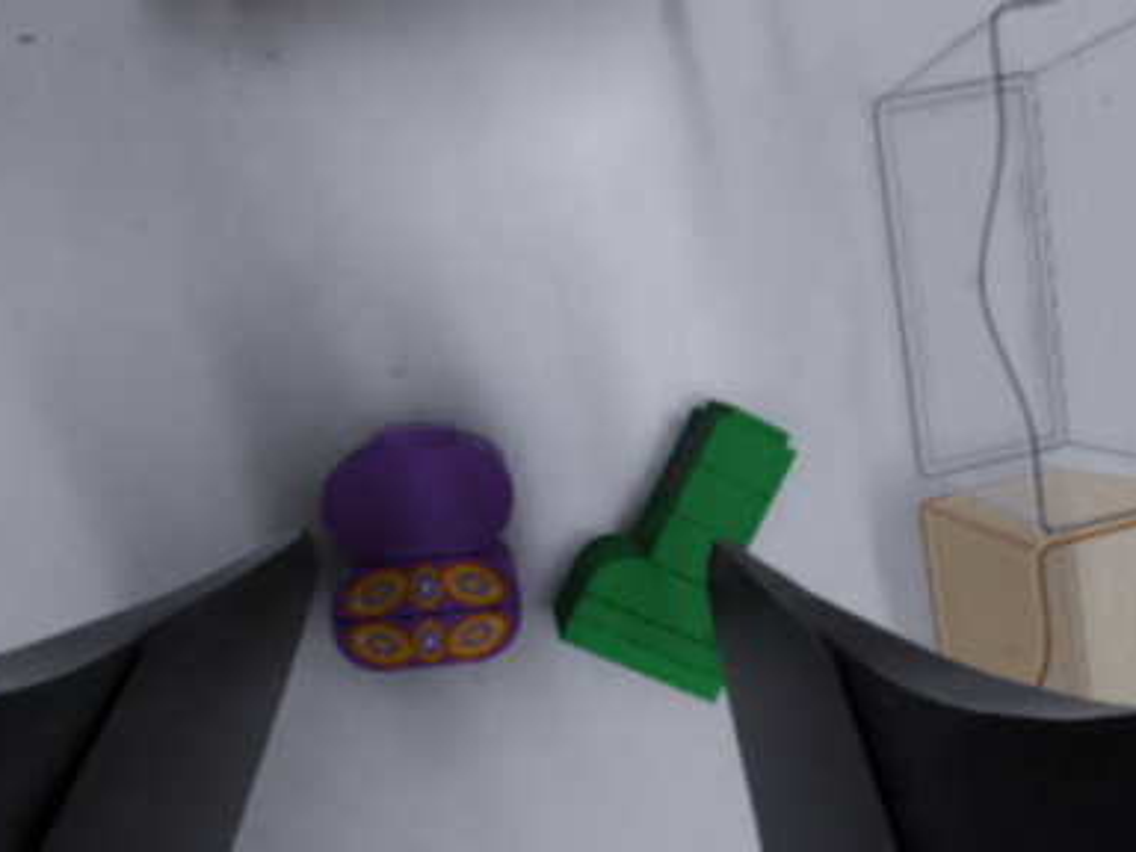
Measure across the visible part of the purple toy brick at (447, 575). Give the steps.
Physical span ≈ 6.0 cm
Edges: (337, 587), (517, 569)
Span in the image = √((517 - 337)² + (587 - 569)²) = 181 px
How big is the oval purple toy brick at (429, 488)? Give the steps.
Physical span ≈ 6.3 cm
Edges: (319, 498), (511, 482)
Span in the image = √((511 - 319)² + (498 - 482)²) = 193 px
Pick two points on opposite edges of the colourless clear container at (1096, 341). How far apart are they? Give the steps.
Physical span ≈ 16.3 cm
Edges: (983, 18), (1109, 520)
Span in the image = √((1109 - 983)² + (520 - 18)²) = 518 px
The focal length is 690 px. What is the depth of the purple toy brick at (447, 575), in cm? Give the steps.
Distance = focal length · physical span / span in the image = 690 · 6.0 / 181 = 22.9 cm
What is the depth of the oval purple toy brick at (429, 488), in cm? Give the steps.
Distance = focal length · physical span / span in the image = 690 · 6.3 / 193 = 22.5 cm
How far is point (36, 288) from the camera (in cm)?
23.7
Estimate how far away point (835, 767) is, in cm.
9.0
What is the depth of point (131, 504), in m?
0.250
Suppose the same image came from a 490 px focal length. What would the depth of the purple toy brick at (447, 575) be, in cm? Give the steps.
Distance = focal length · physical span / span in the image = 490 · 6.0 / 181 = 16.2 cm
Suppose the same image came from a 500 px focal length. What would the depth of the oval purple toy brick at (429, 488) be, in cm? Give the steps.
Distance = focal length · physical span / span in the image = 500 · 6.3 / 193 = 16.3 cm
